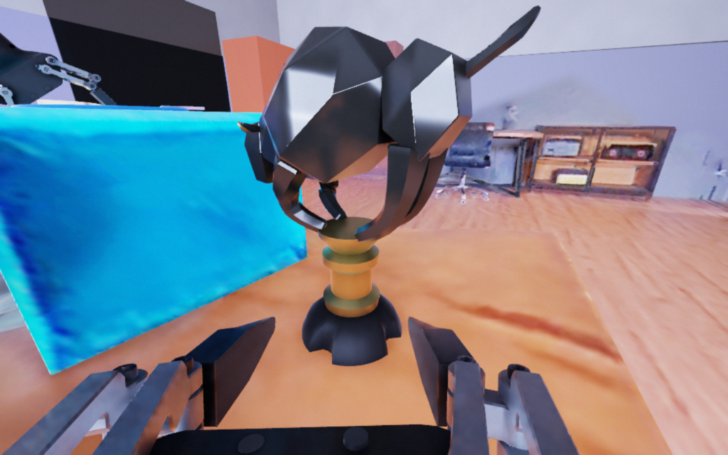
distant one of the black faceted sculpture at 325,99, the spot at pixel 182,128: spot at pixel 182,128
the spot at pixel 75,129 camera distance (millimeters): 174
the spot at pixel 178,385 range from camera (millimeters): 69
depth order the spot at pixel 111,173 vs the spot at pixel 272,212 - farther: spot at pixel 272,212
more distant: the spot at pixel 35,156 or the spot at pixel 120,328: spot at pixel 120,328
